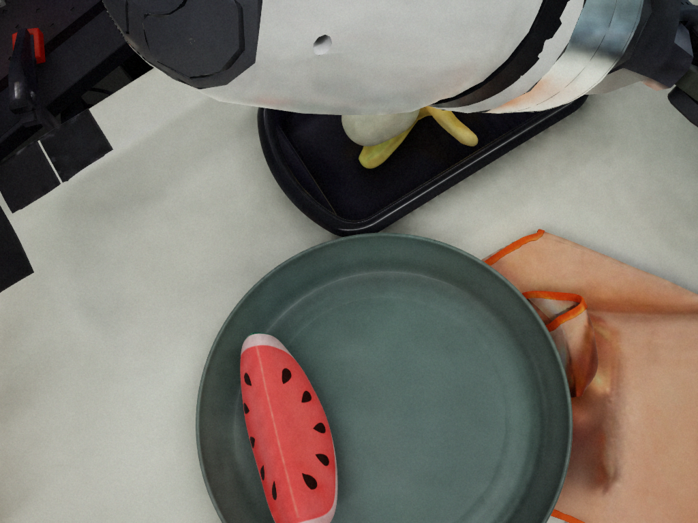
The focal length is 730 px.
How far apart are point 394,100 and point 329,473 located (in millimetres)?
321

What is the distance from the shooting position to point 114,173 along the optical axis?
2.000 ft

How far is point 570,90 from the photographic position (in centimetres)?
26.6

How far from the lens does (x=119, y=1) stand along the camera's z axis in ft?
0.587

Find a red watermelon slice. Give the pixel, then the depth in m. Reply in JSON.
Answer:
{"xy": [296, 440], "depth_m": 0.461}

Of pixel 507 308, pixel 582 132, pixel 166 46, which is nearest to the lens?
pixel 166 46

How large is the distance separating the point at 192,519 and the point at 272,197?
0.818 ft

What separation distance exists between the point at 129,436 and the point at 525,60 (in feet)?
1.391

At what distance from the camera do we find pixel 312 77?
178mm

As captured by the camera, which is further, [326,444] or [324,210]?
[324,210]

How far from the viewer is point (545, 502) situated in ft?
1.506

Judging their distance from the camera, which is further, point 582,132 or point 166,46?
point 582,132

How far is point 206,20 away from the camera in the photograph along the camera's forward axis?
164 mm

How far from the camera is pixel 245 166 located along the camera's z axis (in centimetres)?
59.6

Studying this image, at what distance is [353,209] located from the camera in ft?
1.868

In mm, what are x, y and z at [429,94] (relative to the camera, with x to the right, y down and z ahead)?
(24, -49, 213)

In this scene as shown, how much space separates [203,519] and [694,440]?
338 mm

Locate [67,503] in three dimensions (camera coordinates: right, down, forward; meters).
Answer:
(-0.204, 0.176, 0.528)
